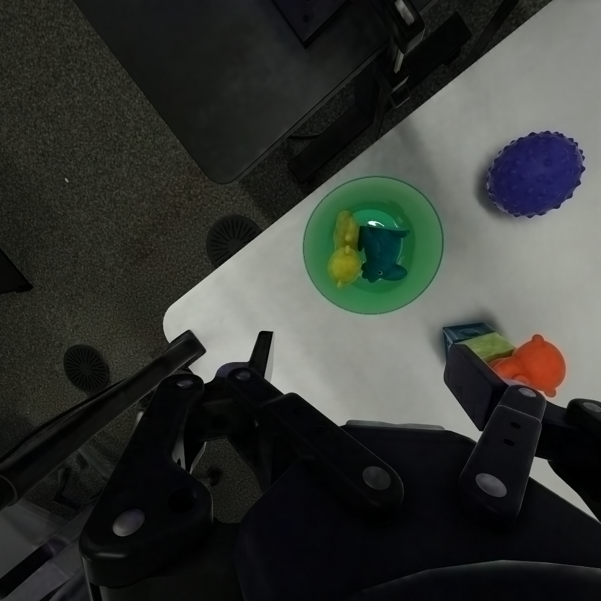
**Question:** How much should the hand move in the plane at right angles to the fingers to point right at the dark teal toy at [378, 251] in centimeters?
**Answer:** right: 5.9, then up: 0.6

**Question:** hmm, the purple ball at [520, 166]... left of my hand or right?
**Answer:** right

**Question:** How far am I from point [472, 274], measured at the fingertips in centimeters? Leave out the unit.
**Answer:** 32.1

**Question:** How far across, left or right, is point [256, 120] from the jaws in centimeters?
**Answer:** left: 7.6

**Question:** Should the TCP slide left or right to align with point [473, 83]?
**Answer:** right

**Question:** Is the gripper going to be short of the purple ball at [520, 166] even after moving 28 centimetres in the direction it points? Write 1 for yes and 0 for no.
**Answer:** 0

**Question:** Given the gripper's current pointing direction, how far ahead of the fingertips is point [473, 83] in centimeters? Leave out the unit.
**Answer:** 28.2

